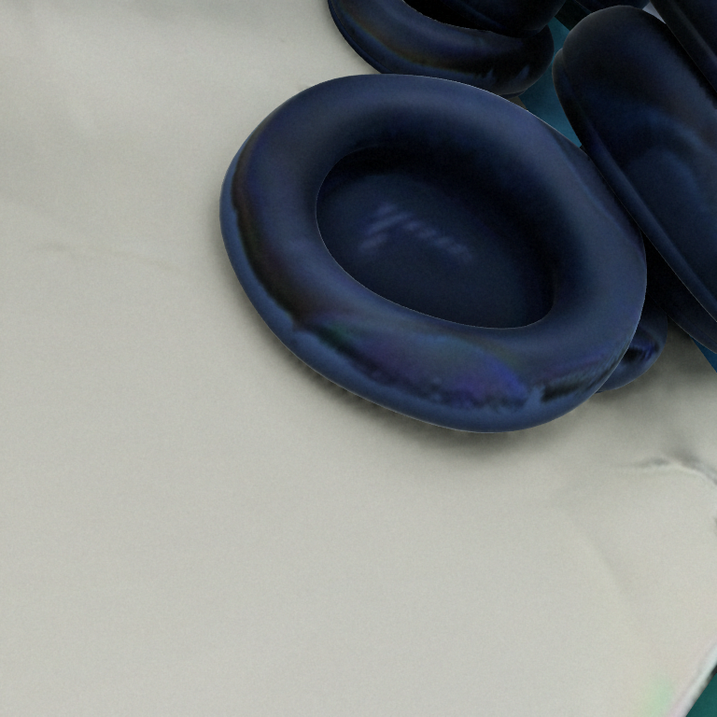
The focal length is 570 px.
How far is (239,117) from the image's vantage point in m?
0.158

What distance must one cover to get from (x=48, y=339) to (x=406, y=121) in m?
0.088

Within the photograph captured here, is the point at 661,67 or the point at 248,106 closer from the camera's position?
the point at 661,67

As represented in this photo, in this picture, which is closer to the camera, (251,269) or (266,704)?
(266,704)

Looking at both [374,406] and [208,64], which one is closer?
[374,406]

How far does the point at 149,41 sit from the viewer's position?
155 millimetres

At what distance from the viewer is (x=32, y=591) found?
90mm

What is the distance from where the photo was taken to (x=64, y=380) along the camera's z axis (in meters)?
0.106

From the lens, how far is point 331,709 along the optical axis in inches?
3.99

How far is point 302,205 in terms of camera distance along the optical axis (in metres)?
0.121

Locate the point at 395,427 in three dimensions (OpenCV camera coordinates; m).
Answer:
(0.009, 0.016, 0.135)

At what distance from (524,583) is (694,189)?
91 mm

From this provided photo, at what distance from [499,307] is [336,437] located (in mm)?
50

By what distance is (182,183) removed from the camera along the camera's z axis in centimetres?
13.9

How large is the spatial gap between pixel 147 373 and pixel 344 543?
0.052 m

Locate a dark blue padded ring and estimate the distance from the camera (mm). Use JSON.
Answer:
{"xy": [474, 313], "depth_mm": 135}

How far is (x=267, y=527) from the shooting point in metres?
0.111

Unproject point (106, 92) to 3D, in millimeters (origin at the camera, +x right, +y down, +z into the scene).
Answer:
(-62, -65, 141)
